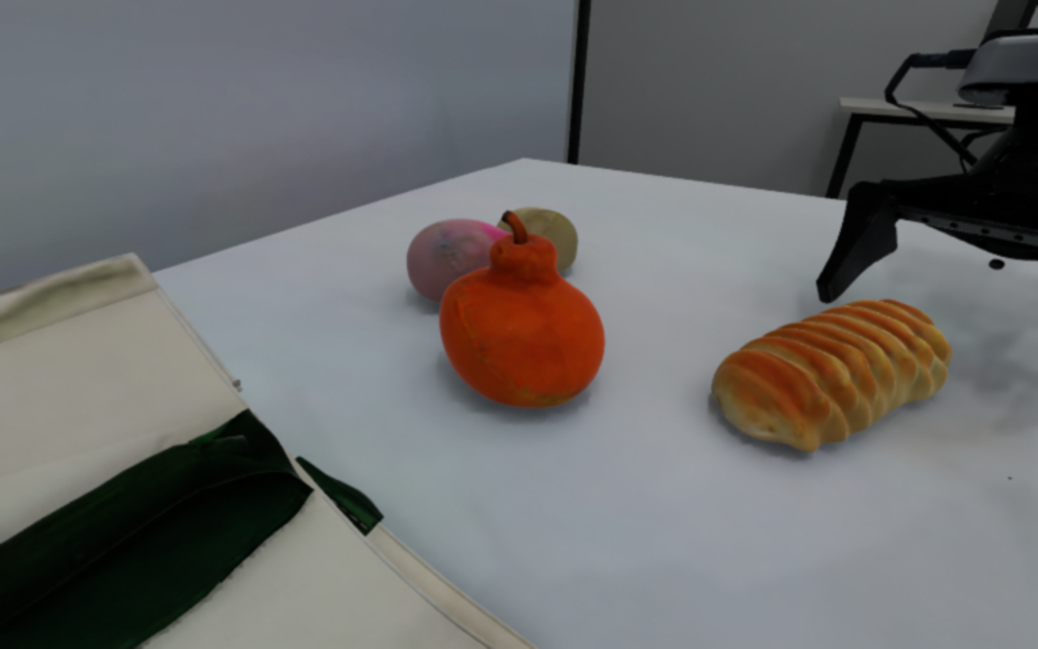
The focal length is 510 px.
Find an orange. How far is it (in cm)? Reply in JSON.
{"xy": [535, 353], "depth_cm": 23.1}
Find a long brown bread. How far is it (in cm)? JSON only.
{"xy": [804, 402], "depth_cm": 22.3}
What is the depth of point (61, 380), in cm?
13.5
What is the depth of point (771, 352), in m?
0.245
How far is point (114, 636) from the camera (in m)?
0.106
